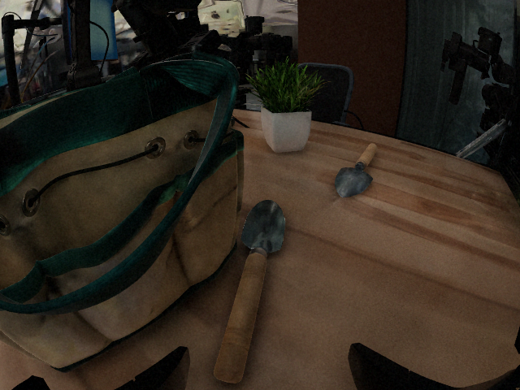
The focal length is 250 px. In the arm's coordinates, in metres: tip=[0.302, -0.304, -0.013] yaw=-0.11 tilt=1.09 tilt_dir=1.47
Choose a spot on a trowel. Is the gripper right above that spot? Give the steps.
Trowel: pixel (262, 234)
Going straight down, the gripper lands at: (269, 376)
Offset right in the image ≈ -0.001 m
Offset up in the image ≈ 0.127 m
Image right, in the arm's axes = (cos(yaw), sin(yaw)) = (cos(-0.11), sin(-0.11)) = (0.994, -0.110)
Image up, in the arm's axes = (-sin(yaw), cos(yaw)) = (0.110, 0.994)
Move = offset right × image right + offset up × image up = -0.001 × (0.994, -0.110) + 0.127 × (0.110, 0.994) = (0.013, 0.126) m
New position = tip + move = (0.302, -0.304) + (0.013, 0.126) = (0.315, -0.178) m
Distance to move = √(0.013² + 0.126²) = 0.127 m
Lined up (within 0.02 m)? 0.127 ≥ 0.02, so no
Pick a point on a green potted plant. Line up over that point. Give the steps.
Green potted plant: pixel (283, 122)
Going straight down, the gripper lands at: (269, 376)
Offset right in the image ≈ 0.038 m
Offset up in the image ≈ 0.312 m
Image right, in the arm's axes = (cos(yaw), sin(yaw)) = (cos(-0.11), sin(-0.11)) = (0.994, -0.110)
Image up, in the arm's axes = (-sin(yaw), cos(yaw)) = (0.110, 0.994)
Move = offset right × image right + offset up × image up = 0.038 × (0.994, -0.110) + 0.312 × (0.110, 0.994) = (0.072, 0.306) m
New position = tip + move = (0.302, -0.304) + (0.072, 0.306) = (0.374, 0.002) m
Distance to move = √(0.072² + 0.306²) = 0.314 m
Lined up to begin with (within 0.02 m)? 0.314 ≥ 0.02, so no
